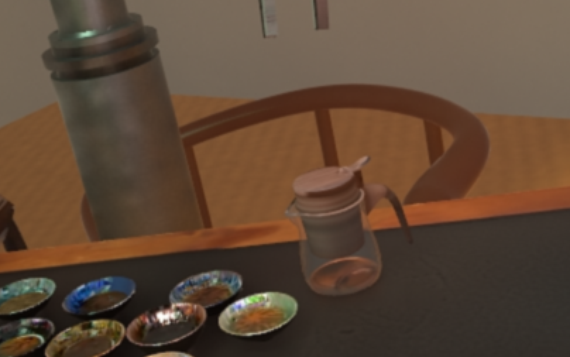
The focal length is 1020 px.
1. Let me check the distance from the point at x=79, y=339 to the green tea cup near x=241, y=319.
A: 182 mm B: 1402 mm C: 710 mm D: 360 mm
A: 182 mm
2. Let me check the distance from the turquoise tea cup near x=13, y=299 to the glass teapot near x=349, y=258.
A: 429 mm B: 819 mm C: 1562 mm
A: 429 mm
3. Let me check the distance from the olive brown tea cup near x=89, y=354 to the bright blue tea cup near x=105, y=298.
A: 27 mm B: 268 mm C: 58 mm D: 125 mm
D: 125 mm
